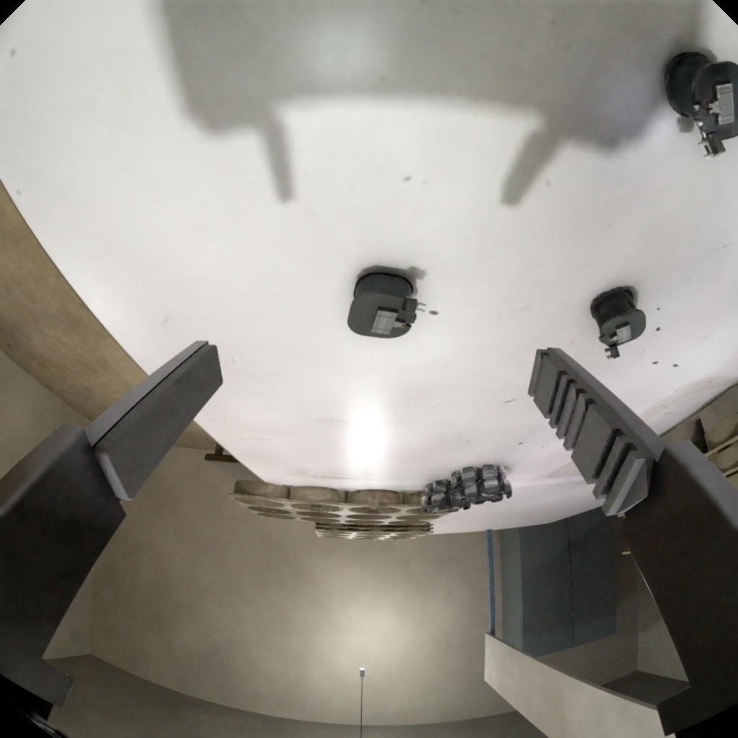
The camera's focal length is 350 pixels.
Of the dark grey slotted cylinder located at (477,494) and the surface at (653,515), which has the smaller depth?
the surface at (653,515)
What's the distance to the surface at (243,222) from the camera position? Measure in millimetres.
~141mm
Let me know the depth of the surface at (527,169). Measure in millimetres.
~115mm
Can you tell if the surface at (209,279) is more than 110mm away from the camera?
yes
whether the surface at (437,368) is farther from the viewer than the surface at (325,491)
no
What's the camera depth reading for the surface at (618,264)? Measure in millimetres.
~151mm
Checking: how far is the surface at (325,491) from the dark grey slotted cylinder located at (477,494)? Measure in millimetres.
~282mm
